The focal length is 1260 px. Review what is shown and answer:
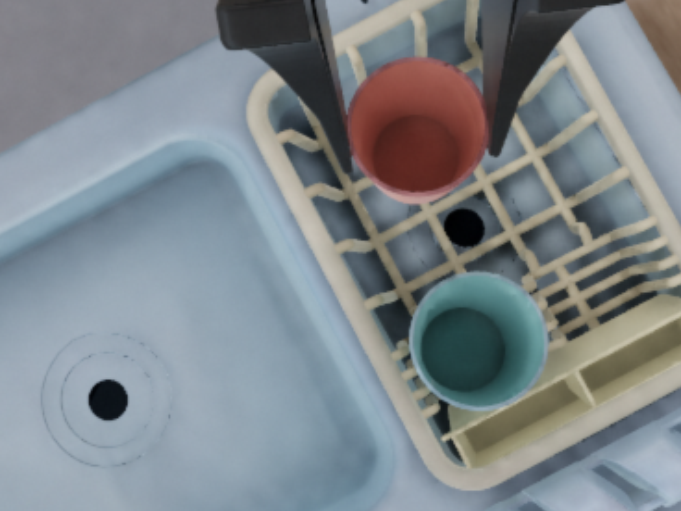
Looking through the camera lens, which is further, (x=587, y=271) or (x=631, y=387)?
(x=587, y=271)

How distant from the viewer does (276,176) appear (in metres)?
0.50

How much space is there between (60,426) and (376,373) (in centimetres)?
15.4

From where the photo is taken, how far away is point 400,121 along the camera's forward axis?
0.44 m

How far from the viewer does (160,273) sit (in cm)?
56.1

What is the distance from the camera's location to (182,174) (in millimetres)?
565

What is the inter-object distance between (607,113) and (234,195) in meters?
0.17

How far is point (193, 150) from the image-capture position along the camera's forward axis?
1.790ft

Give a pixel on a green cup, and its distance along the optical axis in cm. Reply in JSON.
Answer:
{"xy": [489, 360], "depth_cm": 52.7}

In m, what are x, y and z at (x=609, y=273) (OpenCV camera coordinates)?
(0.117, 0.007, 0.551)

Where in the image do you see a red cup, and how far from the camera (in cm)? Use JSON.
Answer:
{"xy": [408, 149], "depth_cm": 43.9}

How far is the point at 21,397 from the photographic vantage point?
0.56 metres

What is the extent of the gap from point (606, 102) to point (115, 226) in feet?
0.73

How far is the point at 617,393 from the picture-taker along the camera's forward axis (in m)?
0.49

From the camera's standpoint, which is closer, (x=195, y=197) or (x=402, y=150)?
(x=402, y=150)

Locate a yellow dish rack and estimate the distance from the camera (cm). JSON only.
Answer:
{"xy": [657, 358], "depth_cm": 52.3}

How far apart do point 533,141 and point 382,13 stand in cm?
9.9

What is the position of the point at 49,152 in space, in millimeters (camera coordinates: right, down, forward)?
(-120, -42, 513)

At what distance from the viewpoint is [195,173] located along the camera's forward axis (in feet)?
1.85

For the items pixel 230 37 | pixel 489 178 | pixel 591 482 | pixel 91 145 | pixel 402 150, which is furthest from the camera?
pixel 489 178
